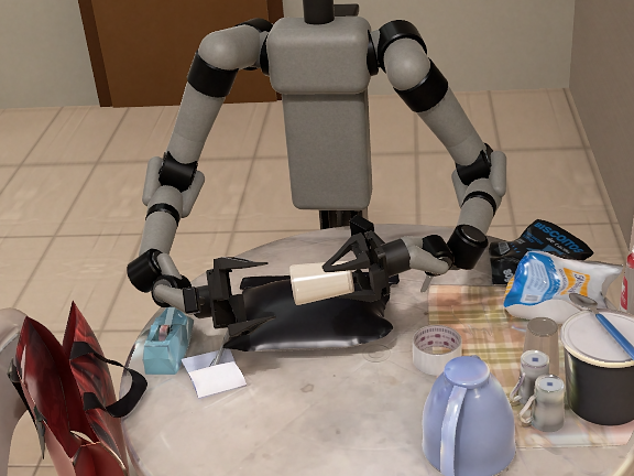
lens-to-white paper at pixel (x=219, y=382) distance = 6ft
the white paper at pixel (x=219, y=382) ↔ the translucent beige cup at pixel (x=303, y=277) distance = 1ft
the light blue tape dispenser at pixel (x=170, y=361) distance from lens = 6ft
